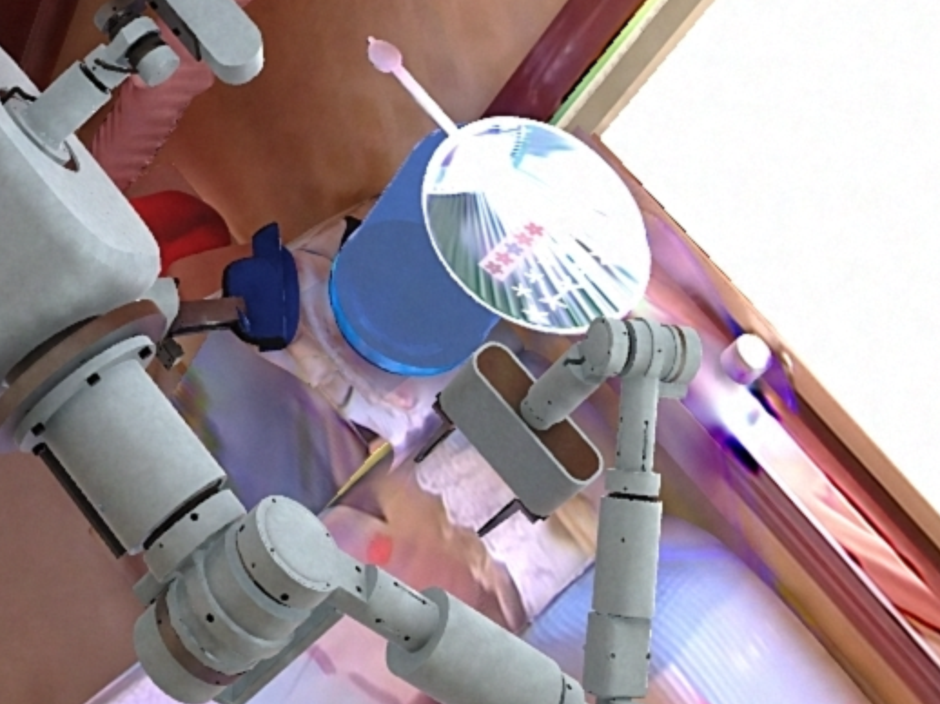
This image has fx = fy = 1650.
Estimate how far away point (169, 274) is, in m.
2.297
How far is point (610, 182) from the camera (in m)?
1.885
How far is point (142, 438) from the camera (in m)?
1.240
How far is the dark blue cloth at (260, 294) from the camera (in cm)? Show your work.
Physical span ≈ 15.2 cm
Opposite edges: (260, 229), (260, 352)
Span in the image = 352 − 229 = 123 px
Distance from the camera = focal length × physical span / span in the image = 1650 × 15.2 / 123 = 203.9 cm
